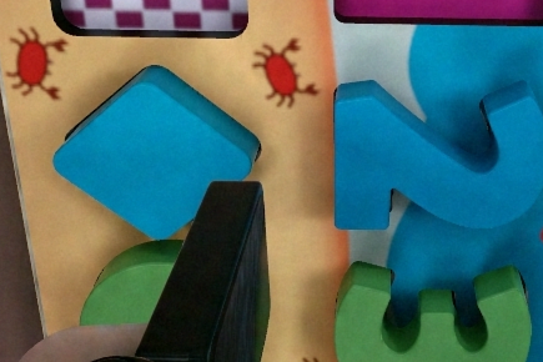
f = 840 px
Query: In which lateral direction, left or right, does point <14, 282> sit relative to the gripper?
Result: left
Query: For the gripper to line up with point <14, 282>, what vertical move in the end effector's frame is needed in m?
Result: 0.037 down
Query: how far forward must the claw go to be level with point <14, 282>
Report lengths in m. Digits only.
Result: 0.046
